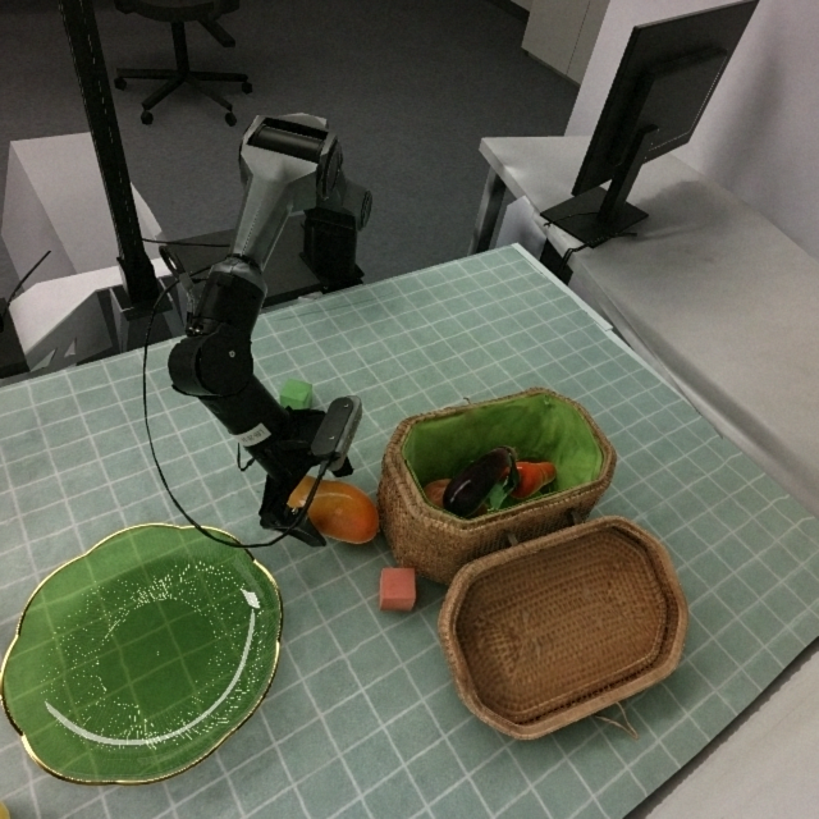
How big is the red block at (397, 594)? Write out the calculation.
Real size ≈ 4.6 cm
Edges: (397, 568), (397, 610)
Size in the image = 610 - 568 = 42 px
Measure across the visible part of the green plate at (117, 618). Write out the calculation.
Real size ≈ 24.1 cm
Edges: (81, 554), (207, 757)
Size in the image = √((207 - 81)² + (757 - 554)²) = 239 px
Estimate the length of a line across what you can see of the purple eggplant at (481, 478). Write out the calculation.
Real size ≈ 3.8 cm
Edges: (465, 466), (492, 487)
Size in the image = √((492 - 465)² + (487 - 466)²) = 34 px
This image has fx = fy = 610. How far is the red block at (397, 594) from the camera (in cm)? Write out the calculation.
Distance from the camera = focal length · real size / size in the image = 610 · 4.6 / 42 = 66.8 cm
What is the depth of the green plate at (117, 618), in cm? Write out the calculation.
Distance from the camera = focal length · real size / size in the image = 610 · 24.1 / 239 = 61.5 cm
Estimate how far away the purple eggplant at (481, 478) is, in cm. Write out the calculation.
Distance from the camera = focal length · real size / size in the image = 610 · 3.8 / 34 = 68.2 cm
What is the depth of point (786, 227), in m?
1.388
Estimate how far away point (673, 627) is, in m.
0.663
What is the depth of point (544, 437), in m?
0.787
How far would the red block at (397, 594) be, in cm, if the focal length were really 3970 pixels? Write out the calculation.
Distance from the camera = focal length · real size / size in the image = 3970 · 4.6 / 42 = 434.8 cm
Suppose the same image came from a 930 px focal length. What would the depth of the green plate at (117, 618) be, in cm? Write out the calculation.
Distance from the camera = focal length · real size / size in the image = 930 · 24.1 / 239 = 93.8 cm
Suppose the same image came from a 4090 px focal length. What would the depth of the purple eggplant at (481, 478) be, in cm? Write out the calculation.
Distance from the camera = focal length · real size / size in the image = 4090 · 3.8 / 34 = 457.1 cm
